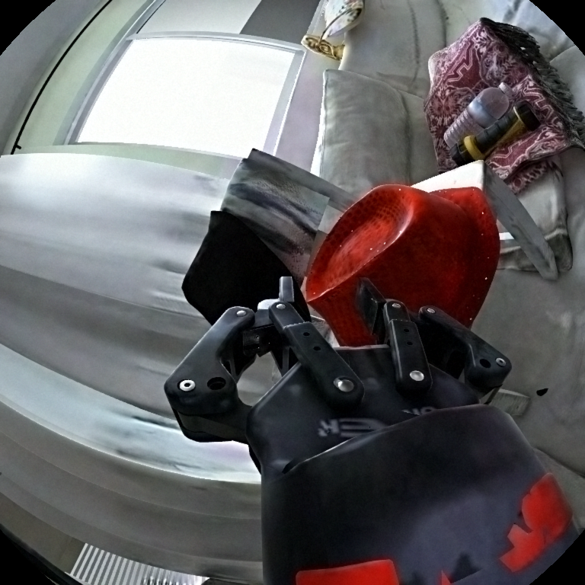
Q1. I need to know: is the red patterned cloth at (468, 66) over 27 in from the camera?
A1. No.

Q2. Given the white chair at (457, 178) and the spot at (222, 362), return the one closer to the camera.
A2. It's the spot at (222, 362).

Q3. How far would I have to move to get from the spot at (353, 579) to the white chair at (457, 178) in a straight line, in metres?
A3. That's roughly 0.326 m.

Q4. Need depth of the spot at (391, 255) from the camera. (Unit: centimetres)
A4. Estimated at 18.8 cm.

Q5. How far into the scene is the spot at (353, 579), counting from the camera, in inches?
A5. The camera is 0.8 in from the spot at (353, 579).

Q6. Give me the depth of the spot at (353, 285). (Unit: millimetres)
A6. The depth is 214 mm.

